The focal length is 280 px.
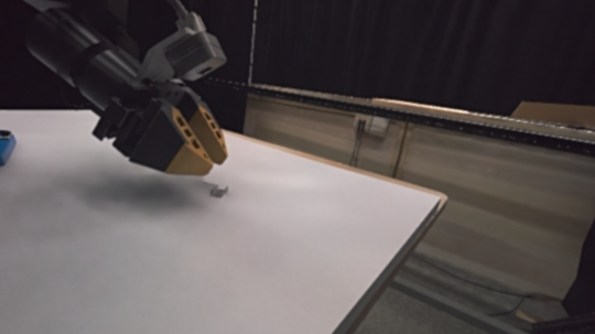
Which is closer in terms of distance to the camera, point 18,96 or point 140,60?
point 18,96

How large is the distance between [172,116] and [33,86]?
161.0 cm

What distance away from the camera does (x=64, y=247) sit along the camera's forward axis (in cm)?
18.7

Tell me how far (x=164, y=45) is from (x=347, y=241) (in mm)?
230

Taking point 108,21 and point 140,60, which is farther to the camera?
point 140,60

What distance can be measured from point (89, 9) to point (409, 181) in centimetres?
147.6

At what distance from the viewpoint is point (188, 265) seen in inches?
7.35

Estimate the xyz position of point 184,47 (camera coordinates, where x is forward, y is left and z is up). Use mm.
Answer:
(244, 97, 100)

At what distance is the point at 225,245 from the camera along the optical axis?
0.216m

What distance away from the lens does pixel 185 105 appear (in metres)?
0.310

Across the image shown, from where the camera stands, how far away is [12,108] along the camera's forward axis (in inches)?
50.57

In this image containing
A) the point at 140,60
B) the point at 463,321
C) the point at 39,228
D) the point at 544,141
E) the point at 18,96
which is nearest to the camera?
the point at 39,228

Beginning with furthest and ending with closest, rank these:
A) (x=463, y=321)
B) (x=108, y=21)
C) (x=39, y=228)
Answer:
(x=463, y=321)
(x=108, y=21)
(x=39, y=228)

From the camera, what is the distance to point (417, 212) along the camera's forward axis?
33.0 centimetres

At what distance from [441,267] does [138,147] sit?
155.6 centimetres

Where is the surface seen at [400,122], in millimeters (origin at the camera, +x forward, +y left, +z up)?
(1481, -515, 217)

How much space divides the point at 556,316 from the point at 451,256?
0.427 m

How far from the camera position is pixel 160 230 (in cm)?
22.4

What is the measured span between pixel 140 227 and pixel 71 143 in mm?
306

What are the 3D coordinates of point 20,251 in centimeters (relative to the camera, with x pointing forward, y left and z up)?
(17.7, 18.3, -5.6)

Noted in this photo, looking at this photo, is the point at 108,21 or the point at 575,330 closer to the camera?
the point at 108,21

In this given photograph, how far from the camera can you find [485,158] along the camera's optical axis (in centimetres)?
131.9

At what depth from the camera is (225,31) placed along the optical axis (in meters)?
1.717
